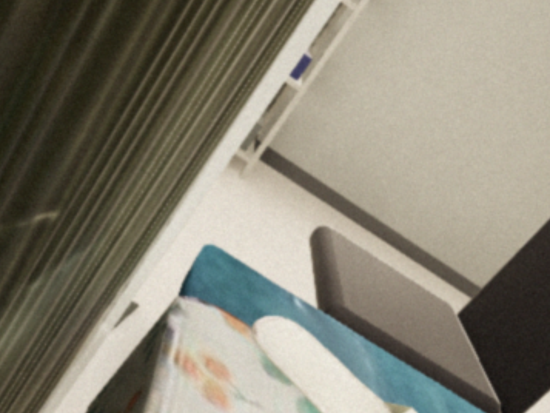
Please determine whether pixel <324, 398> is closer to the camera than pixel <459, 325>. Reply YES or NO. YES
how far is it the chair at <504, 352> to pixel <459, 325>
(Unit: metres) Straight-line distance, the chair at <504, 352> to pixel <459, 325>: 0.17 meters.
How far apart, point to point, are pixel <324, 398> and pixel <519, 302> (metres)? The straight-line distance between pixel <324, 398> and pixel <519, 302> is 1.18 meters.
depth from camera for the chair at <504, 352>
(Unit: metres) The chair at <504, 352> sits 1.46 meters from the camera.
